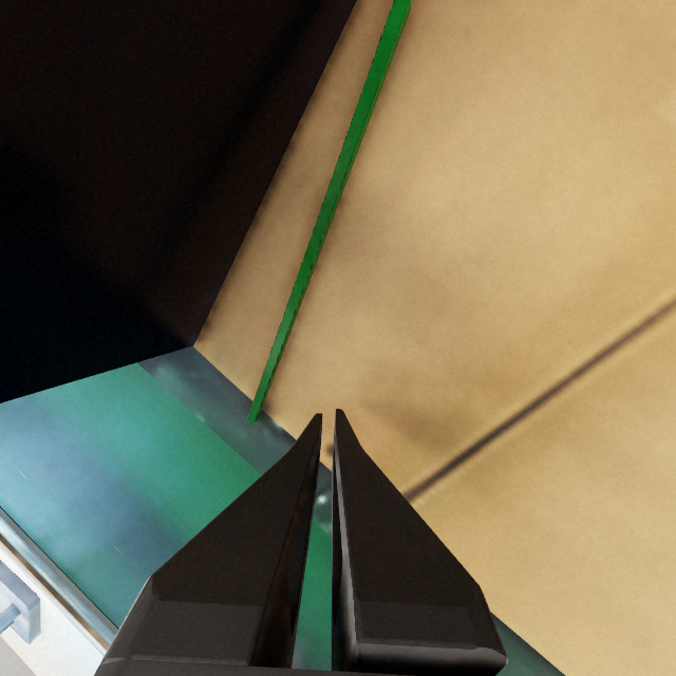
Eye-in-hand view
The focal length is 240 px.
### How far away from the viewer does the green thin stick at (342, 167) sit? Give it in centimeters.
About 9.8 centimeters

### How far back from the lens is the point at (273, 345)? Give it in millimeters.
About 129 millimeters

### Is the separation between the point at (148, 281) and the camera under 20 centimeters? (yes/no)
Yes

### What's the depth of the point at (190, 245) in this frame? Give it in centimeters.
About 9.7 centimeters

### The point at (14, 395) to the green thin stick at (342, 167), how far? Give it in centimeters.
About 14.3 centimeters

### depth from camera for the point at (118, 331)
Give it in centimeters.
About 9.6 centimeters

